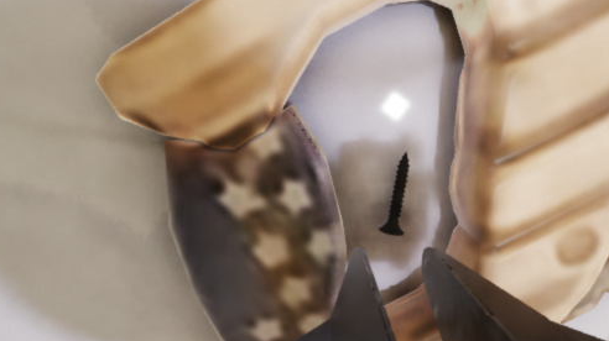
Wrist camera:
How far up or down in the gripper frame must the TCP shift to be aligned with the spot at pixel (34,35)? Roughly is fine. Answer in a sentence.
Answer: Nudge it 2 inches up.
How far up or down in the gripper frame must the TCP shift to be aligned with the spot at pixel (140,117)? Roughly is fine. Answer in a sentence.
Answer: Nudge it 1 inch up.
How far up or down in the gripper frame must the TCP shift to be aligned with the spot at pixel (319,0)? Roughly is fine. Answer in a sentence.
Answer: Nudge it 2 inches up.
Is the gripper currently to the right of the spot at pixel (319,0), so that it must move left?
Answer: Yes
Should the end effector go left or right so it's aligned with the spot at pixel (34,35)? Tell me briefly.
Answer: Left for the spot at pixel (34,35).
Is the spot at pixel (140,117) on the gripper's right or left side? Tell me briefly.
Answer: Left, that's it.
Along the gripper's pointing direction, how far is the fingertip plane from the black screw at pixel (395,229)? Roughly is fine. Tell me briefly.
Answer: 1 inch ahead.
